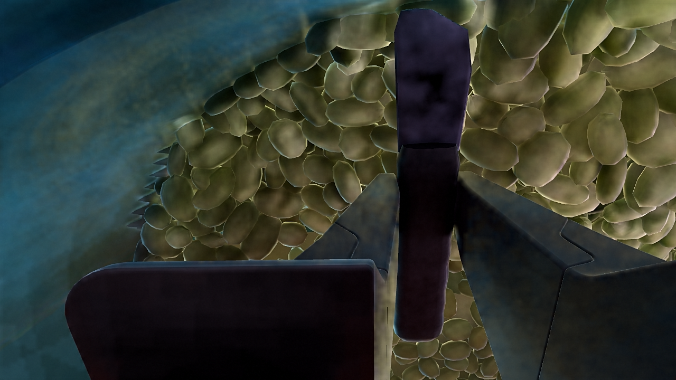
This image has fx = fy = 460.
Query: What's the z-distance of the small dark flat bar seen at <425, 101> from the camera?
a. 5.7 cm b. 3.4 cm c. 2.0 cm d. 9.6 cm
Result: d
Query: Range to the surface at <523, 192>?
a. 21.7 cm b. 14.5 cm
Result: b
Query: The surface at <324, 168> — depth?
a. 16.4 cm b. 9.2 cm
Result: a
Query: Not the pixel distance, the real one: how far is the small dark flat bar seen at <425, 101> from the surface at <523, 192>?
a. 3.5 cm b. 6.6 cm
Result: b
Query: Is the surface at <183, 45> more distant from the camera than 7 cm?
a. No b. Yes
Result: b
